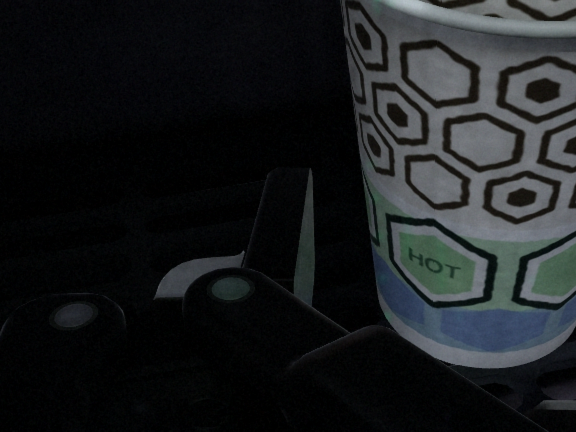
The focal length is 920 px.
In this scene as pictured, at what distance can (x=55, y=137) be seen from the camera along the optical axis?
327 millimetres

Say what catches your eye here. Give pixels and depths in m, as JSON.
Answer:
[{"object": "paper cup", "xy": [453, 136], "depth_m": 0.190}]

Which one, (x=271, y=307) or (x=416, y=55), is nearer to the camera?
(x=271, y=307)

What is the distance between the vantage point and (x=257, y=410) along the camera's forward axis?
114 millimetres

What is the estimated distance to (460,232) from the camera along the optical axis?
21.0cm

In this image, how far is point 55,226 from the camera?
0.983ft

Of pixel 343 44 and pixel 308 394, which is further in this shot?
pixel 343 44

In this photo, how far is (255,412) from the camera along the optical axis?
0.375 feet

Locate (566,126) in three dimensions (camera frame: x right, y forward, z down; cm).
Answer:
(5.5, 18.2, -1.8)

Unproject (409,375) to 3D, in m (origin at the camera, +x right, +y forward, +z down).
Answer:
(0.012, 0.089, 0.015)

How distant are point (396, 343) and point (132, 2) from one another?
0.229 metres

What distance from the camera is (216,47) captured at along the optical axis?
0.316m

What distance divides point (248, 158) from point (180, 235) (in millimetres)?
43

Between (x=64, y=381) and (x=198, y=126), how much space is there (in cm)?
24.0

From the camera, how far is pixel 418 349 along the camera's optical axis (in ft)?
0.305

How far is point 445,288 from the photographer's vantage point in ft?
0.746

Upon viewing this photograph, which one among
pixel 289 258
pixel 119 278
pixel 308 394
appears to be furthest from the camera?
pixel 119 278

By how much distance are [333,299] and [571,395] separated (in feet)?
0.273
